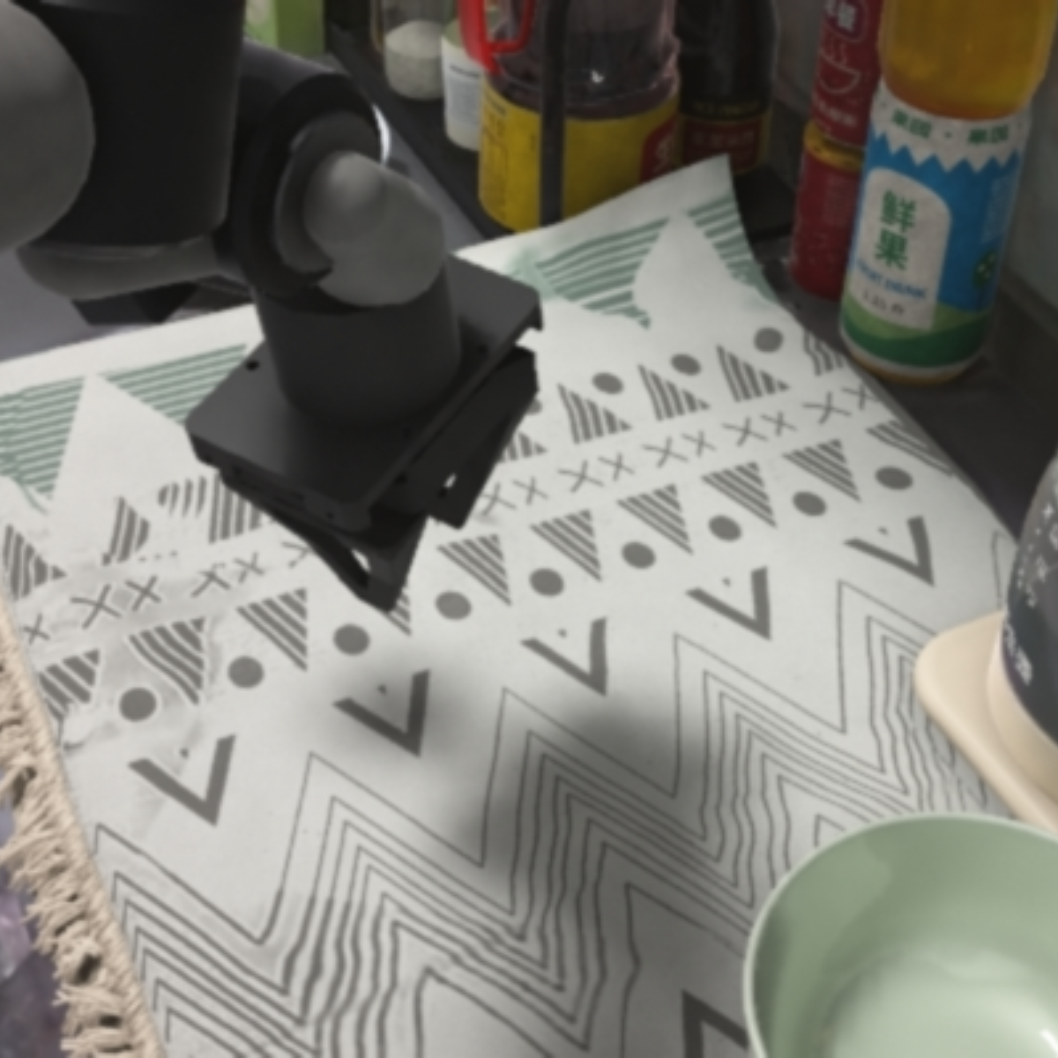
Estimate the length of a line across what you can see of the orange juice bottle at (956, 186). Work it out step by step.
Physical size ≈ 7.4 cm
Edge pixels: (862, 168), (1015, 198)
Apparent size = √((1015 - 862)² + (198 - 168)²) = 156 px
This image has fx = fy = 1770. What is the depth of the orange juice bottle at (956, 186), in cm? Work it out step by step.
Depth = focal length × physical size / apparent size = 1770 × 7.4 / 156 = 84.0 cm
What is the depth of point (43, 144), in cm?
33.9
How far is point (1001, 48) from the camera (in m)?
0.775
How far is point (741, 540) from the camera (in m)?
0.802
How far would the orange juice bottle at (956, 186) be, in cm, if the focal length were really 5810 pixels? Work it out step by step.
Depth = focal length × physical size / apparent size = 5810 × 7.4 / 156 = 275.6 cm
